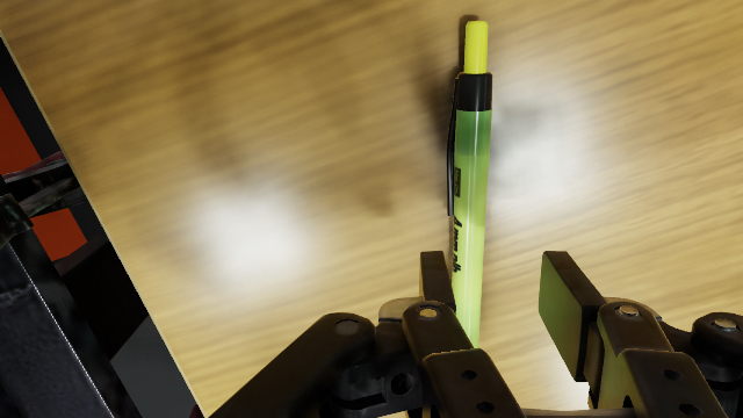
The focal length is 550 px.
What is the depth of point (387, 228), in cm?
22.7
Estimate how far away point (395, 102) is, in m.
0.210
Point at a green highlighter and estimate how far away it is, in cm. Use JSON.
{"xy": [474, 127], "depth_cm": 19.9}
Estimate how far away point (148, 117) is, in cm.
21.5
